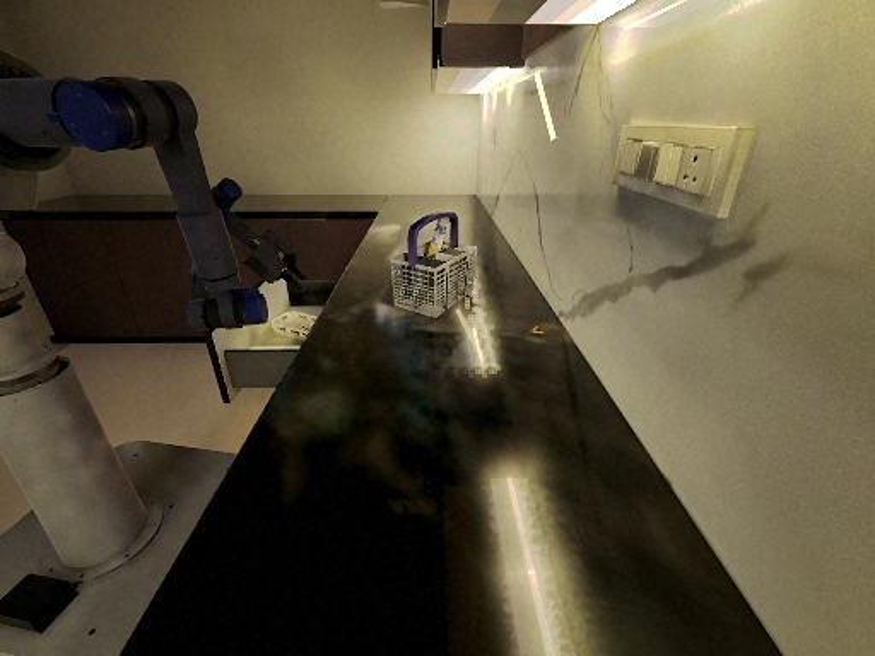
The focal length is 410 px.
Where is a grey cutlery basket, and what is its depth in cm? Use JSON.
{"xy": [419, 291], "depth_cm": 100.6}
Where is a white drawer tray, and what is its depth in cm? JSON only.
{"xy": [308, 323], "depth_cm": 140.0}
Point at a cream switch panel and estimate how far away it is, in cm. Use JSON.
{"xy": [687, 158], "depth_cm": 46.3}
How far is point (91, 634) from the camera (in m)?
0.859
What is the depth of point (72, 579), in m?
0.942
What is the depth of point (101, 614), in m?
0.886
